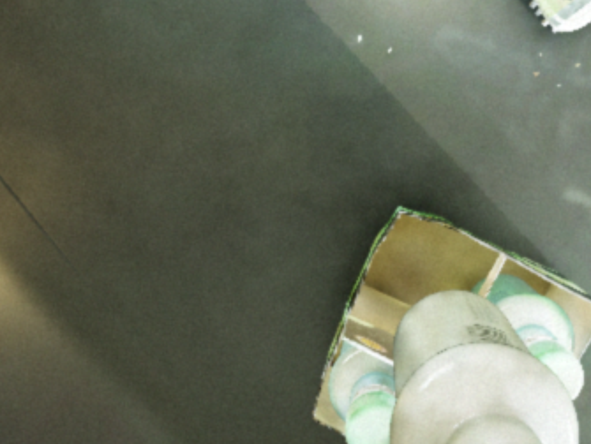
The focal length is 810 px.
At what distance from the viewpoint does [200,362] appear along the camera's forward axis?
51.3 centimetres

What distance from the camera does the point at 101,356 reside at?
1.707 ft

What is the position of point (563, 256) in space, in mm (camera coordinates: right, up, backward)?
(164, -21, -483)

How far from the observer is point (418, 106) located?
487 millimetres

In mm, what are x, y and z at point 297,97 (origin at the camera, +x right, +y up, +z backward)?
(3, 73, -494)

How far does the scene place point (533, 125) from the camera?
480 millimetres

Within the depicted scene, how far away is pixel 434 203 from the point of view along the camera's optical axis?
19.27 inches

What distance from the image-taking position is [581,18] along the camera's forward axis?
1.461 feet

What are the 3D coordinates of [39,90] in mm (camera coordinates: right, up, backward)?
(-150, 76, -512)

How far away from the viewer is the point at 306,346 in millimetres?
505

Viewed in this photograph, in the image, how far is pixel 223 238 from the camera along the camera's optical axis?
50.6 centimetres

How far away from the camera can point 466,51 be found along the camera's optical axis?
481mm
